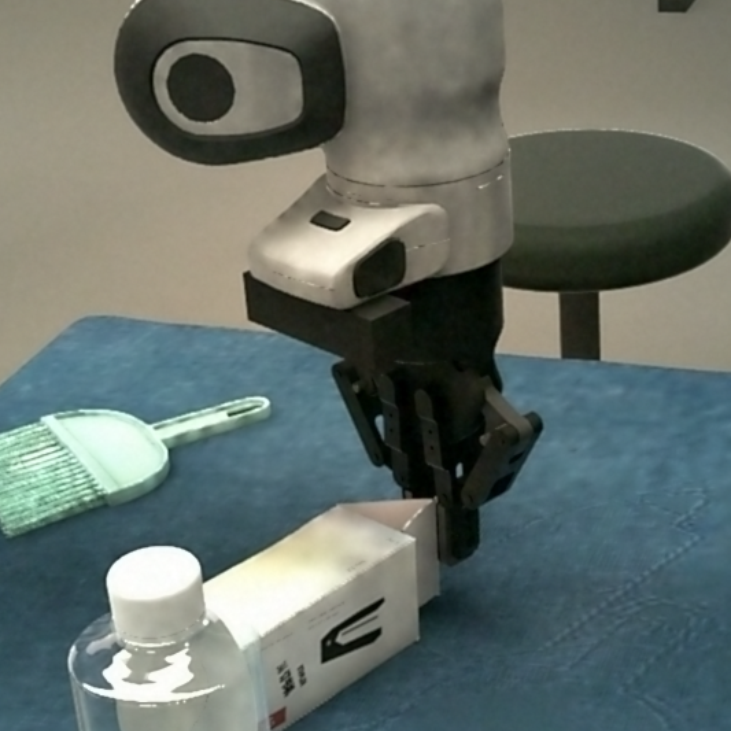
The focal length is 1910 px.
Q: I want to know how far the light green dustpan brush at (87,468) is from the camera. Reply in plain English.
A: From the lens, the light green dustpan brush at (87,468) is about 114.9 centimeters away.
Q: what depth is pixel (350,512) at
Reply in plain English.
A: Along the camera's viewing axis, pixel (350,512) is 97.4 centimeters out.
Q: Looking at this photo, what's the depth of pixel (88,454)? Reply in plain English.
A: In this image, the depth of pixel (88,454) is roughly 116.3 centimeters.
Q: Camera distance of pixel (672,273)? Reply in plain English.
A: Pixel (672,273) lies at roughly 189.7 centimeters from the camera.
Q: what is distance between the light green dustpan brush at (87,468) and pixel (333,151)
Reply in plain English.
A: The segment joining the light green dustpan brush at (87,468) and pixel (333,151) has a length of 34.6 centimeters.
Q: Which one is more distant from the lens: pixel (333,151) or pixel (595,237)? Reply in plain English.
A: Of the two, pixel (333,151) and pixel (595,237), the farther is pixel (595,237).
